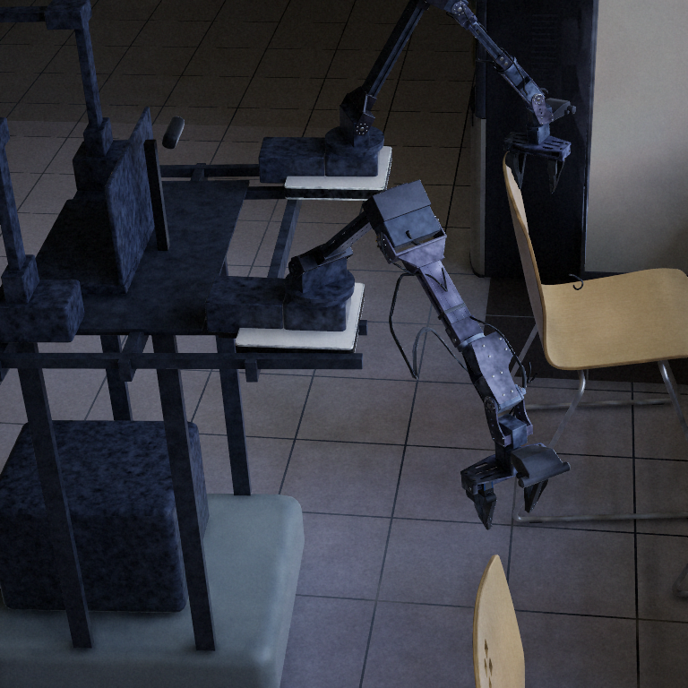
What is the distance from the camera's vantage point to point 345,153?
301.8 cm

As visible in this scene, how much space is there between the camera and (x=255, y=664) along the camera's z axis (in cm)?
307.4

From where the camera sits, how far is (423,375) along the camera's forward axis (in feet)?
13.94

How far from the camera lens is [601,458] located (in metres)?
3.90

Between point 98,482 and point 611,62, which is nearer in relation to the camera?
point 98,482

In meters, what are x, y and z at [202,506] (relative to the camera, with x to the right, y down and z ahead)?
(-0.318, 0.364, 3.342)

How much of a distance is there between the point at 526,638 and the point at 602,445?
2.461 ft

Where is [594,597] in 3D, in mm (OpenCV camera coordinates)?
(581, 590, 3463)

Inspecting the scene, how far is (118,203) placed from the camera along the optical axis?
105.96 inches

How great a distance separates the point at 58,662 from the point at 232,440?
64.2 centimetres

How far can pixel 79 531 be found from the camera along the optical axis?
306.9 cm

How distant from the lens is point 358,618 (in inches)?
135.45

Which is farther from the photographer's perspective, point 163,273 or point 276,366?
point 163,273

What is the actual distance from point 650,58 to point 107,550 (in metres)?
1.96

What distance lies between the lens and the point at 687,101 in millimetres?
3997

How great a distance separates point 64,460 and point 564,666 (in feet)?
3.89

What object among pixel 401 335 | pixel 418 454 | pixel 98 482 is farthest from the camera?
pixel 401 335
